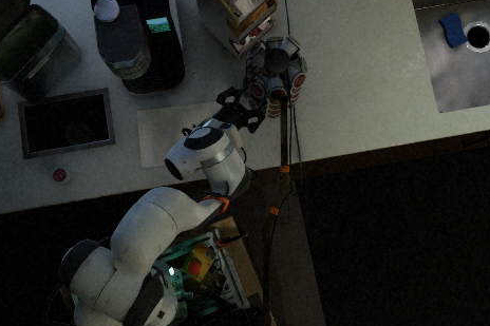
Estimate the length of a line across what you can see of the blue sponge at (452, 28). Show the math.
Real size ≈ 11.5 cm
Opposite edges: (447, 16), (459, 45)
Apparent size = √((459 − 447)² + (45 − 16)²) = 31 px
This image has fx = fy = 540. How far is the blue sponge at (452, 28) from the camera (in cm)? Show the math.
Depth = focal length × real size ÷ apparent size = 540 × 11.5 ÷ 31 = 200.3 cm
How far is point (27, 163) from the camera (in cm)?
168.8
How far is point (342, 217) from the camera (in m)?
2.536
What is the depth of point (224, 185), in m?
1.292
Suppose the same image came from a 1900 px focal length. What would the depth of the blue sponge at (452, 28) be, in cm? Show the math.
Depth = focal length × real size ÷ apparent size = 1900 × 11.5 ÷ 31 = 704.8 cm
